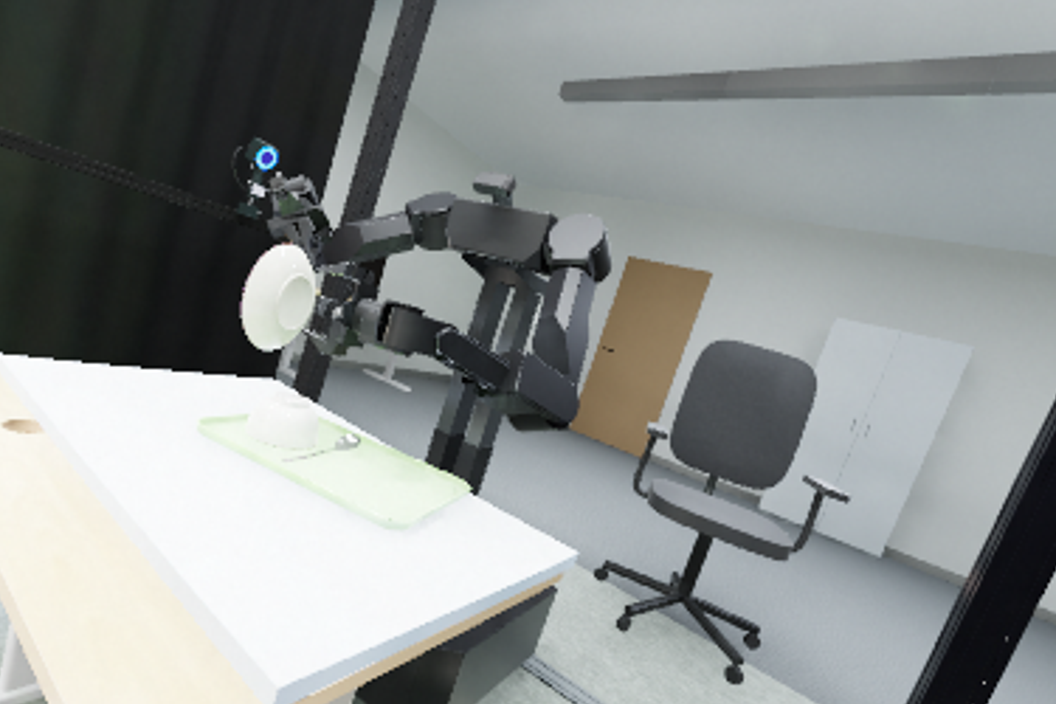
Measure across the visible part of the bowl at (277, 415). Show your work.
Real size ≈ 10.3 cm
Edge pixels: (248, 420), (317, 420)
Size in the image = 317 - 248 = 69 px
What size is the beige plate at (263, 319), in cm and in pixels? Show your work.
Real size ≈ 16.5 cm
Edge pixels: (278, 244), (278, 345)
Size in the image = 345 - 244 = 101 px
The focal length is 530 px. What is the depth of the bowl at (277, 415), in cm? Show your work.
Depth = focal length · real size / size in the image = 530 · 10.3 / 69 = 79.1 cm
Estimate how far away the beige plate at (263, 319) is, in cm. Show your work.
Depth = focal length · real size / size in the image = 530 · 16.5 / 101 = 86.6 cm
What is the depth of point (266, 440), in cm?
80.5
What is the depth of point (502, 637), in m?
1.249
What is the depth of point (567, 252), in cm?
106.3
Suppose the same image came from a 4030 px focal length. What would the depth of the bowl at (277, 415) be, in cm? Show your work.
Depth = focal length · real size / size in the image = 4030 · 10.3 / 69 = 601.6 cm
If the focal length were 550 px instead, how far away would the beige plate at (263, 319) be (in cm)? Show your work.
Depth = focal length · real size / size in the image = 550 · 16.5 / 101 = 89.9 cm
